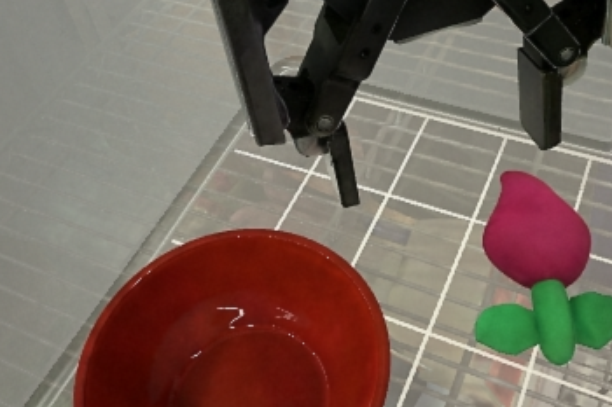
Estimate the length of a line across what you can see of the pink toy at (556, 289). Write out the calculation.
Actual size ≈ 9.2 cm
Edges: (550, 363), (564, 200)
Size in pixels = √((564 - 550)² + (363 - 200)²) = 164 px
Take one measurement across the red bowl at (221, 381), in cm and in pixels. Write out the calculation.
Actual size ≈ 15.8 cm
Edges: (80, 358), (389, 358)
Size in pixels = 389 - 80 = 309 px
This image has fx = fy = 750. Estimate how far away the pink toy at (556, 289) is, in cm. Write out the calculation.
Depth = focal length × actual size / size in pixels = 750 × 9.2 / 164 = 42.1 cm
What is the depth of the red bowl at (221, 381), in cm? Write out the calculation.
Depth = focal length × actual size / size in pixels = 750 × 15.8 / 309 = 38.3 cm
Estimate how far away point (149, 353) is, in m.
0.422
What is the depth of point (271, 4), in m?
0.225
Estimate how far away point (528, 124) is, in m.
0.298
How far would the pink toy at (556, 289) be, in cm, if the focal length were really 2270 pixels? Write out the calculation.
Depth = focal length × actual size / size in pixels = 2270 × 9.2 / 164 = 127.3 cm
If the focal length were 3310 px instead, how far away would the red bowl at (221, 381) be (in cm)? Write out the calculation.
Depth = focal length × actual size / size in pixels = 3310 × 15.8 / 309 = 169.2 cm
